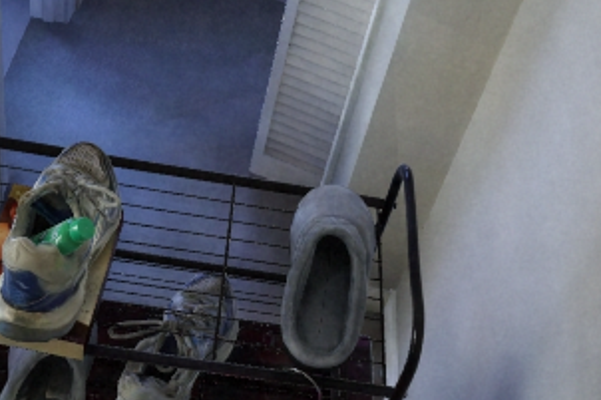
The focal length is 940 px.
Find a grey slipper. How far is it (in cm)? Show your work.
Position in the image: (329, 231)
Opposite edges: (286, 275), (367, 283)
Size in the image = √((367 - 286)² + (283 - 275)²) = 81 px
Physical size ≈ 9.0 cm
Distance from the camera = focal length · physical size / size in the image = 940 · 9.0 / 81 = 104.4 cm
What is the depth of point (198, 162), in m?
2.790
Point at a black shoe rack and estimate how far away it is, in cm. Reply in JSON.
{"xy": [166, 361], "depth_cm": 98.3}
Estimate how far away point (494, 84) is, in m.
1.913
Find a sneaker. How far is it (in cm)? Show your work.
Position in the image: (42, 295)
Opposite edges: (11, 224), (95, 260)
Size in the image = √((95 - 11)² + (260 - 224)²) = 91 px
Physical size ≈ 9.0 cm
Distance from the camera = focal length · physical size / size in the image = 940 · 9.0 / 91 = 93.0 cm
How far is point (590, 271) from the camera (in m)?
1.301
